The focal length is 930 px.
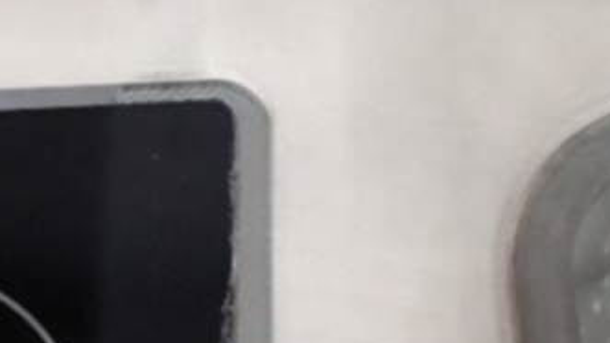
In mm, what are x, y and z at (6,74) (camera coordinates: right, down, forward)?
(-74, -24, 229)

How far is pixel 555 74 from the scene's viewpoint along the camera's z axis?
0.726ft

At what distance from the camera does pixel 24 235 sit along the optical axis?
0.206 m

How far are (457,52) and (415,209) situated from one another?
0.041m

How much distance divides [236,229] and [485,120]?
62 mm

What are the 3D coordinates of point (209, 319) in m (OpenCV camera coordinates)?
(-0.020, 0.032, 0.196)

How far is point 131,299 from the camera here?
0.199 m

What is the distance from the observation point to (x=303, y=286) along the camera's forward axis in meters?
0.203

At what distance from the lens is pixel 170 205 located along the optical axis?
0.208m

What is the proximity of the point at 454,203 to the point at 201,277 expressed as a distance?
58 millimetres

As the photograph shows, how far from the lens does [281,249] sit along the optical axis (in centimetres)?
20.7

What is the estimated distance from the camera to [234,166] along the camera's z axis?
211mm

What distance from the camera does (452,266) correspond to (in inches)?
8.01

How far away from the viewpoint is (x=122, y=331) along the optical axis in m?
0.196

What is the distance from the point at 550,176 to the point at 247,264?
67 millimetres

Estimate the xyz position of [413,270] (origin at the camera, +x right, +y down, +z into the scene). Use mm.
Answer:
(23, 21, 203)
